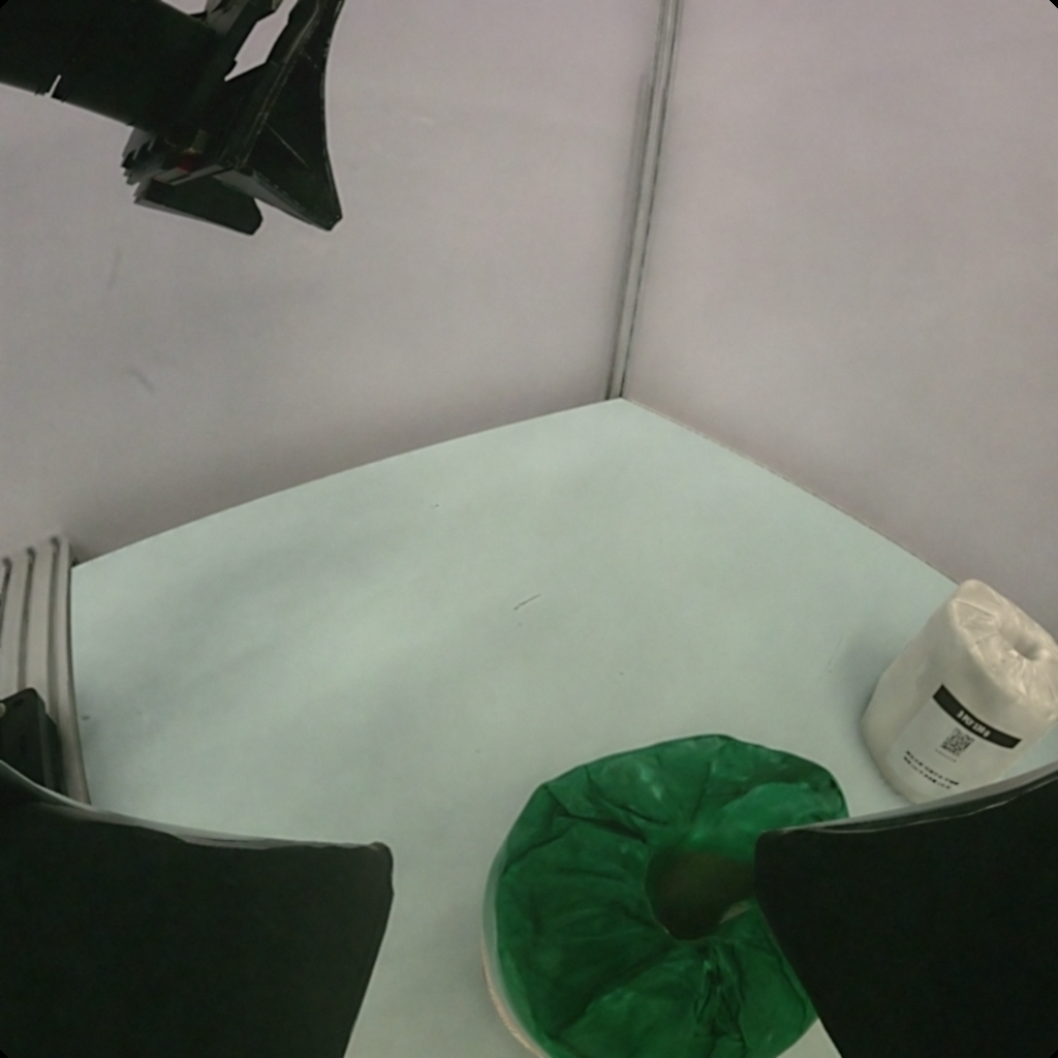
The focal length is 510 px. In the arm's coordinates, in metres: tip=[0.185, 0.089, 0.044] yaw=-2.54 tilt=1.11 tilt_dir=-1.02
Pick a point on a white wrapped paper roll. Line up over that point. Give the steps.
White wrapped paper roll: at (953, 717)
Where the gripper would land: (548, 898)
Offset right in the image ≈ 0.232 m
Offset up in the image ≈ 0.070 m
Image right, in the arm's axes = (cos(yaw), sin(yaw)) = (cos(-2.54), sin(-2.54)) = (-0.824, -0.566)
Image up, in the arm's axes = (-sin(yaw), cos(yaw)) = (0.566, -0.824)
Move = offset right · image right + offset up · image up = 0.232 · (-0.824, -0.566) + 0.070 · (0.566, -0.824) = (-0.152, -0.189) m
New position = tip + move = (0.185, 0.089) + (-0.152, -0.189) = (0.033, -0.100) m
Distance to move = √((-0.152)² + (-0.189)²) = 0.243 m
Lined up before the move (within 0.02 m)? 0.243 ≥ 0.02, so no
